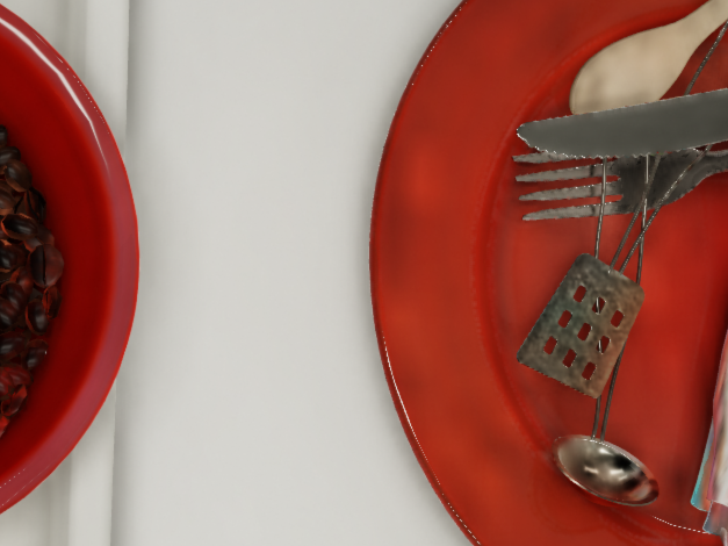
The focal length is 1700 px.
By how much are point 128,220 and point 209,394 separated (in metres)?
0.082

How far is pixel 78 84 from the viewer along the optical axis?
46.1 centimetres

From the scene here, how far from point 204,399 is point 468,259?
0.307ft

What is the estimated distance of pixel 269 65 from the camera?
54.4cm

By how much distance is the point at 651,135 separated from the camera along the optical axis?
56.0 centimetres

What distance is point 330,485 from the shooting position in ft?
1.728

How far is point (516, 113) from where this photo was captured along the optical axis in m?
0.551

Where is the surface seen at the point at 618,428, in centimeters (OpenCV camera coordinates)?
(8.2, 5.0, 55.3)

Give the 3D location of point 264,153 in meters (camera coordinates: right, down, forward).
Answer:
(-0.032, -0.038, 0.538)

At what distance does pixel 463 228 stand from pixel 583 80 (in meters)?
0.068

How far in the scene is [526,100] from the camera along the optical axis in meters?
0.553

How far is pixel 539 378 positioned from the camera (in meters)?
0.549

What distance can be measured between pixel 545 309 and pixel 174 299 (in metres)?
0.117

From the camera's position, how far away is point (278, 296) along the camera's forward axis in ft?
1.746
